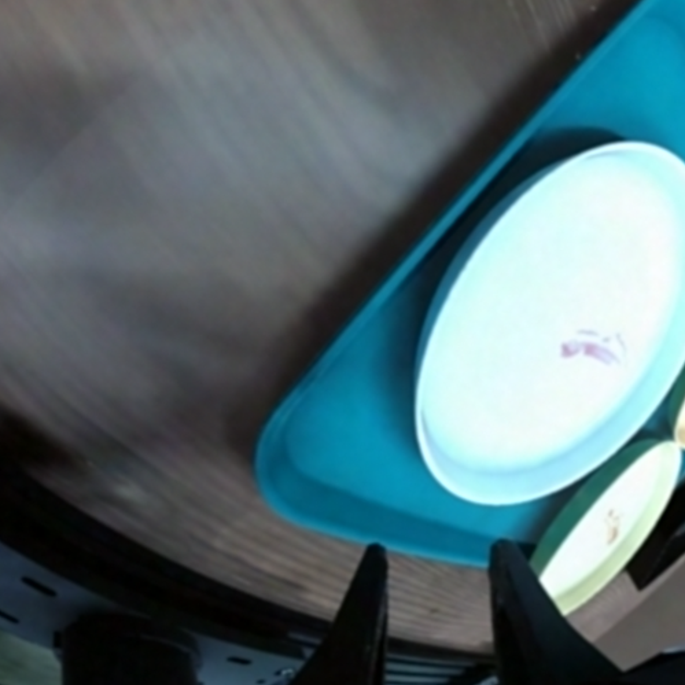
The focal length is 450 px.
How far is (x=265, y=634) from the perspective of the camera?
0.24m

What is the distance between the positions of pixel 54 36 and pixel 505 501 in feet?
0.86

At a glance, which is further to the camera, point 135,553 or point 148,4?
point 135,553

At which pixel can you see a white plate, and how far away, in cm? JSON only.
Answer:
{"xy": [623, 258], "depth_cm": 18.1}

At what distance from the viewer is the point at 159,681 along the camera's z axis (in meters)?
0.14

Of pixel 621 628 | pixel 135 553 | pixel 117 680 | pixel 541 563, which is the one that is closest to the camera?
pixel 117 680

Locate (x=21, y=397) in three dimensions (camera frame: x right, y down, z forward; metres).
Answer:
(-0.121, 0.024, 0.141)

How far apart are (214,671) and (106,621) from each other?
0.08 metres

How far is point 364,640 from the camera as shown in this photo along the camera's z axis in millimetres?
73

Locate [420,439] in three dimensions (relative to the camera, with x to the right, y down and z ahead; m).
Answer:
(0.029, 0.037, 0.167)

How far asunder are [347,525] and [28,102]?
204mm

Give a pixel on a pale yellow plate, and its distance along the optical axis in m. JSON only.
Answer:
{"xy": [637, 490], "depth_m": 0.324}

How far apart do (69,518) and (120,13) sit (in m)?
0.19

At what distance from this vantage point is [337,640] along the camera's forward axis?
0.239 ft

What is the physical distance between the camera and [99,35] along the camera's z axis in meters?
0.10

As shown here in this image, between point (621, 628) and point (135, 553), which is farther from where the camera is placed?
point (621, 628)

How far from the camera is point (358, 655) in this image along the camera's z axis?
0.226 ft

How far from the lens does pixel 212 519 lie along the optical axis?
19.7 cm

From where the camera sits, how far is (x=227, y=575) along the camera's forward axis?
0.22 metres
